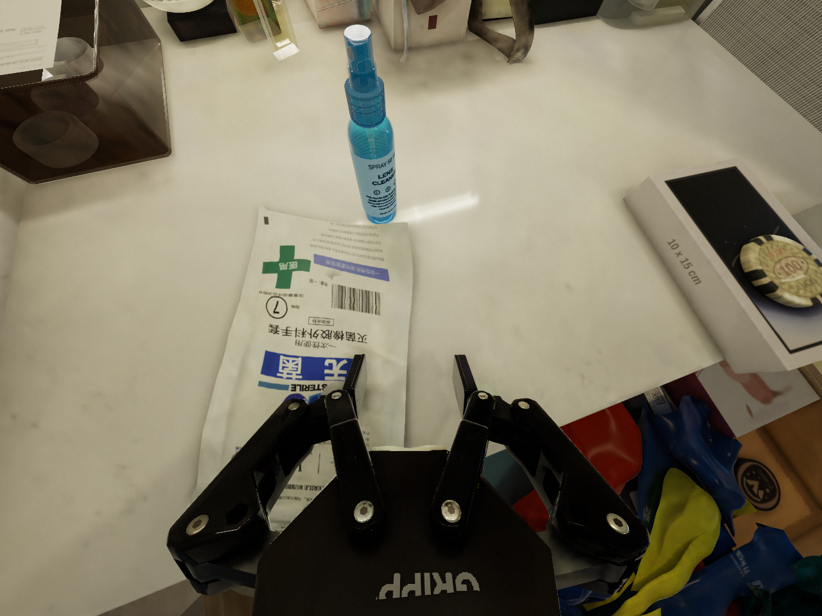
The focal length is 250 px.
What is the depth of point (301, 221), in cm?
22.5
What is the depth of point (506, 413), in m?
0.120
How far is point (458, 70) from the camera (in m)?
0.306
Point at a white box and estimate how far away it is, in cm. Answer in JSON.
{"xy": [751, 337], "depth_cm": 18.3}
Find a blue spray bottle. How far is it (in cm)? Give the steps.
Pixel: (374, 165)
Edge pixels: (350, 151), (394, 149)
Span in the image = √((394 − 350)² + (151 − 149)²) = 44 px
Real span ≈ 3.0 cm
Distance = focal length × real span / span in the image = 250 × 3.0 / 44 = 17.0 cm
